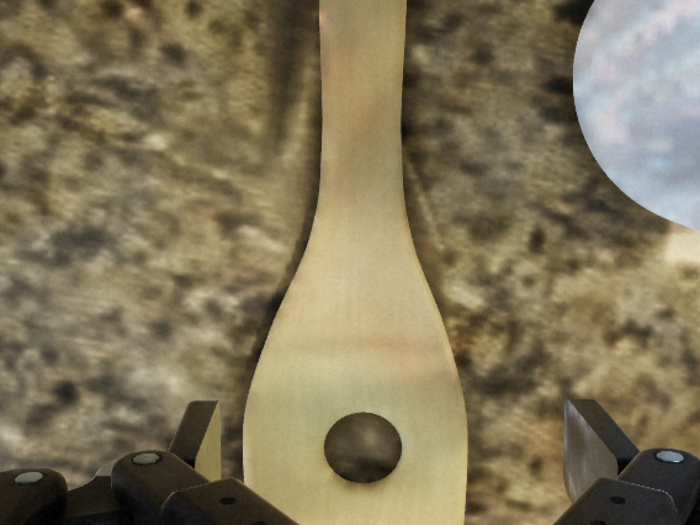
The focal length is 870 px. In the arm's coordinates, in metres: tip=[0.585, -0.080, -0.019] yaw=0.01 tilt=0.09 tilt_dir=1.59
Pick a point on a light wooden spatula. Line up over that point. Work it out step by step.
Light wooden spatula: pixel (350, 307)
Going straight down, the gripper lands at: (383, 401)
Error right in the picture ≈ -0.009 m
Error up in the picture ≈ 0.025 m
Picture right, in the arm's axes = (cos(yaw), sin(yaw)) = (cos(0.01), sin(0.01)) = (1.000, 0.010)
Picture up, in the arm's axes = (-sin(yaw), cos(yaw)) = (-0.010, 1.000)
Move = error right * picture right + error up * picture up = -0.009 * (1.000, 0.010) + 0.025 * (-0.010, 1.000) = (-0.009, 0.025) m
Goal = tip + move = (0.585, -0.080) + (-0.009, 0.025) = (0.576, -0.055) m
Distance to move = sqrt((-0.009)^2 + 0.025^2) = 0.027 m
Lined up to begin with (within 0.02 m)? 0.027 >= 0.02, so no
